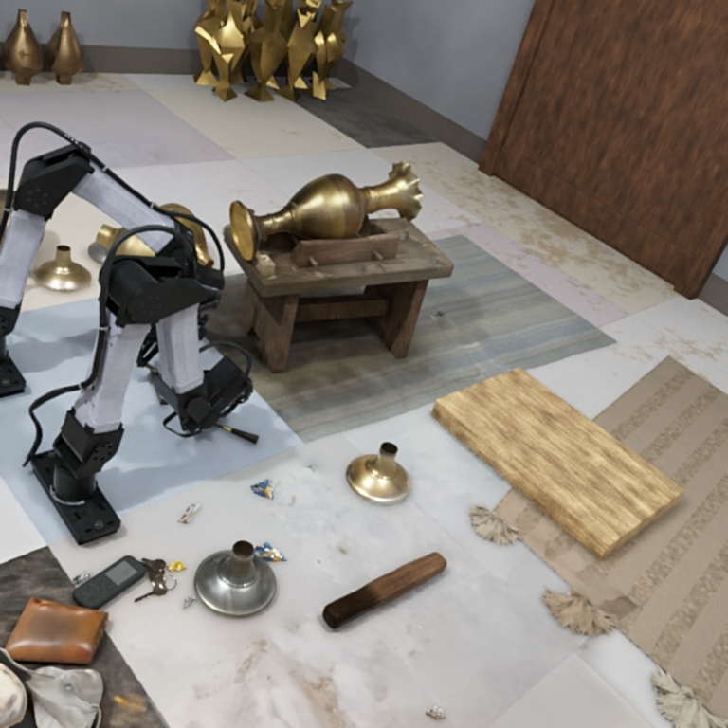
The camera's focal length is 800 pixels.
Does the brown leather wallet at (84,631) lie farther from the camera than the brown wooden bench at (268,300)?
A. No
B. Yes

A.

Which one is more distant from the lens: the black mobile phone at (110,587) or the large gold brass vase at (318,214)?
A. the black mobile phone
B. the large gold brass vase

B.

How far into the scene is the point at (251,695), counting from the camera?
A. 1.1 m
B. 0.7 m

A.

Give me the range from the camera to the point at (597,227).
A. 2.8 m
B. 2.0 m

A.

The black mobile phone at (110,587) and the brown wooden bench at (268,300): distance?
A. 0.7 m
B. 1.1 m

A.

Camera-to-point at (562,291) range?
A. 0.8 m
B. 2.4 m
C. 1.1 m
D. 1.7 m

B.

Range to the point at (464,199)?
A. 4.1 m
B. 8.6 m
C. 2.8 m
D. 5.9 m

C.

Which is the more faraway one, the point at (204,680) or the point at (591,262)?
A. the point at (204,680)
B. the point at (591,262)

B.

